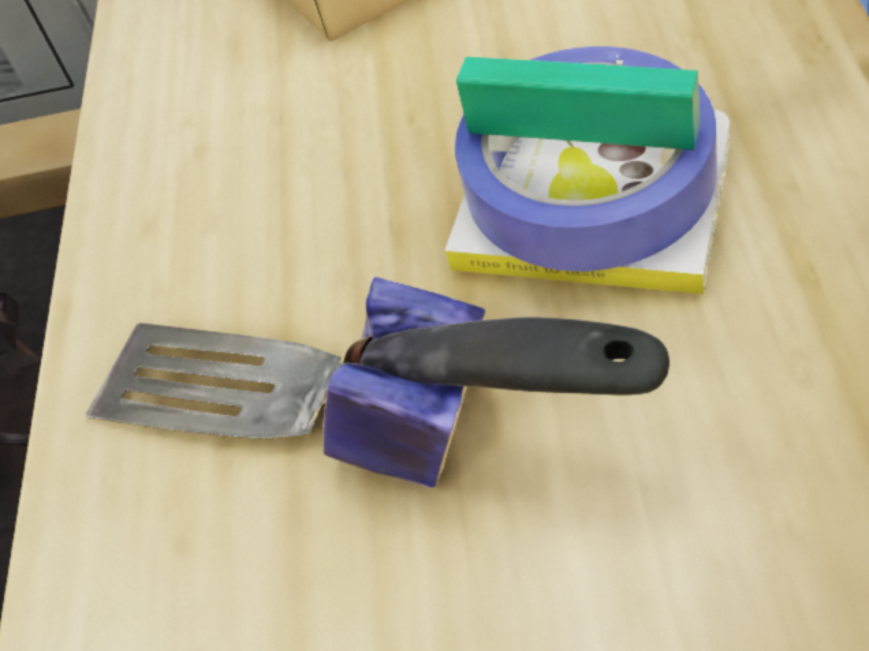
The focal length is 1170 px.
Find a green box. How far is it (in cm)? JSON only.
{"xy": [499, 98], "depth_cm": 44.2}
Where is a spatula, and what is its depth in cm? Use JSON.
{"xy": [416, 380], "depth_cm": 37.7}
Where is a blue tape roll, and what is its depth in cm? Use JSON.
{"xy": [678, 182], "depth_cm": 43.2}
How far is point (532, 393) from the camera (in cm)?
42.3
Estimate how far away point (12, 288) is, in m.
1.62
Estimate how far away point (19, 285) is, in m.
1.62
